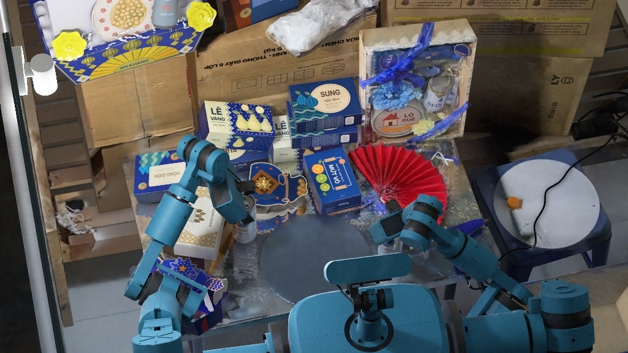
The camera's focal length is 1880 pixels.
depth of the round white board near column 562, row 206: 4.45 meters
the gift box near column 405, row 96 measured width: 0.26 meters
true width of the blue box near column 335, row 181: 0.10 meters
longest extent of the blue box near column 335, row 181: 0.15 meters
